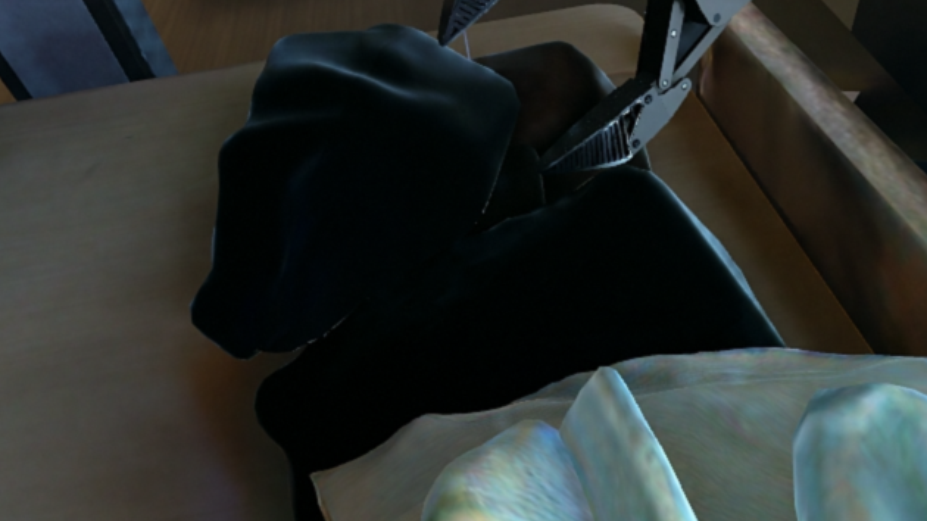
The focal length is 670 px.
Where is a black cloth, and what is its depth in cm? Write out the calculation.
Location: (342, 169)
Opposite edges: (224, 141), (438, 251)
Size in pixels = sqrt((438 - 224)^2 + (251 - 141)^2) = 241 px
True size ≈ 11.0 cm
Distance = focal length * true size / size in pixels = 670 * 11.0 / 241 = 30.6 cm
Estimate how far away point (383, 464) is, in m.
0.27
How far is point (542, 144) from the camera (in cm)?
39.9
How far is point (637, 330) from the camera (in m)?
0.30
